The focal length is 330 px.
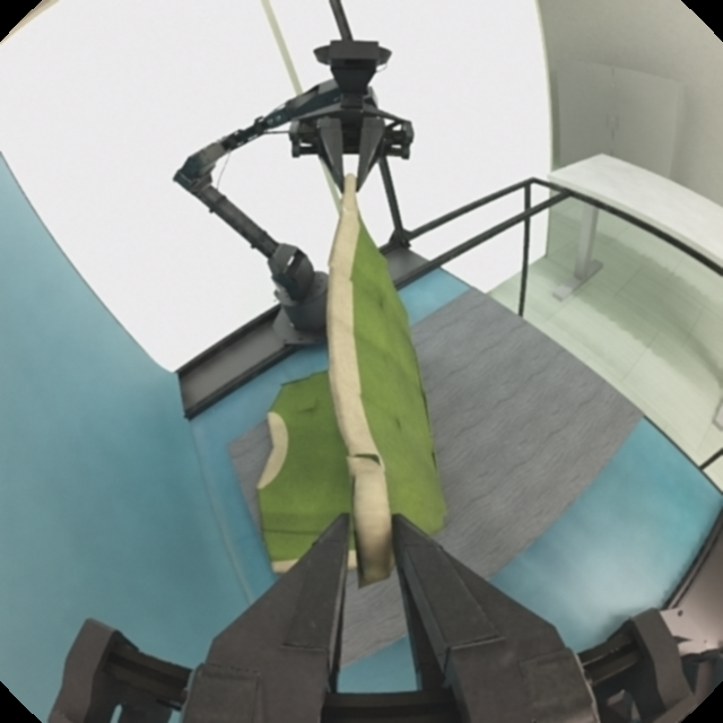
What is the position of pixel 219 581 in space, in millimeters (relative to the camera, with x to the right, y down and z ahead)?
(-221, 342, 406)

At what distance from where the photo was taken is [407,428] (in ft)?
0.831

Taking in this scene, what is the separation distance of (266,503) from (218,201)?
539 mm

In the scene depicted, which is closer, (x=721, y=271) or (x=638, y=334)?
(x=721, y=271)

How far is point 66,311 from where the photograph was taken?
1.343 feet

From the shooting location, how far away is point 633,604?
25.5cm

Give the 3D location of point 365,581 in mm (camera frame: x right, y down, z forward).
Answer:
(2, 87, 112)

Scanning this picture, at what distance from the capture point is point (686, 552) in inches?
10.21

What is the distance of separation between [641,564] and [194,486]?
752 mm

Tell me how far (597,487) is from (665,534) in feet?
0.489

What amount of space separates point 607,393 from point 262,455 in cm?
49.4

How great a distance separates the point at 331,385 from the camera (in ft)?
0.651

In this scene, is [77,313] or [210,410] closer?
[77,313]

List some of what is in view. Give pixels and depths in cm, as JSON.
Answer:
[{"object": "shirt", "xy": [345, 465], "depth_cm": 40.7}]

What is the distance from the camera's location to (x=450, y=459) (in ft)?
1.250

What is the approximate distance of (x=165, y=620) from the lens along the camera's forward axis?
0.256m

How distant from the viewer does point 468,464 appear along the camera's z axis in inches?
14.56

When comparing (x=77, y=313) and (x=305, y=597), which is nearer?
(x=305, y=597)
